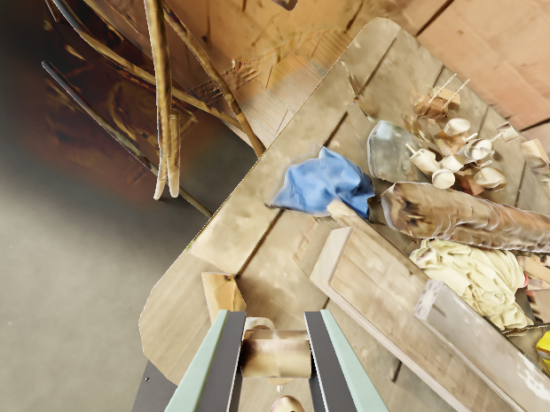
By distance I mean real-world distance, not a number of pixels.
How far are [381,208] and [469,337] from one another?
0.148 m

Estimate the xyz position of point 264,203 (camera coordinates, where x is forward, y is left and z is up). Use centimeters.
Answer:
(23.3, 1.1, 0.3)

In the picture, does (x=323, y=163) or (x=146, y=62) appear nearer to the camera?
(x=323, y=163)

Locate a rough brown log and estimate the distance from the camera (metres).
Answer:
[436, 218], 0.221 metres

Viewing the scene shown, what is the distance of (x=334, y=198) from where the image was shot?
0.760 feet

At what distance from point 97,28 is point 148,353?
1651 mm

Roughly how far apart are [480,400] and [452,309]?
3.72 inches

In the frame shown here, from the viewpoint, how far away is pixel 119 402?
2.626 feet

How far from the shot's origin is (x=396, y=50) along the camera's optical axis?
13.86 inches

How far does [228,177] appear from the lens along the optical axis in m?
1.114

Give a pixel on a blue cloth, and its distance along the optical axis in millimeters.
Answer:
(334, 185), 237 millimeters

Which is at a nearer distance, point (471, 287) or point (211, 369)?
point (211, 369)

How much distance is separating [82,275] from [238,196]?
1.040 meters

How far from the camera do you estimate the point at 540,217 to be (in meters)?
0.286

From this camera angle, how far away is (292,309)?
215 millimetres

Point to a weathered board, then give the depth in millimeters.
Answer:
(380, 294), 194 millimeters

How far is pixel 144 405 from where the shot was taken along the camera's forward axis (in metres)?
0.538

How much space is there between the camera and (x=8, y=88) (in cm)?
93.3

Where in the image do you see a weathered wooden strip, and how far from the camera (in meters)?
(465, 335), 0.191 meters

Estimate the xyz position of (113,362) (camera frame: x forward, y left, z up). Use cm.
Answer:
(82.2, 65.0, -63.6)
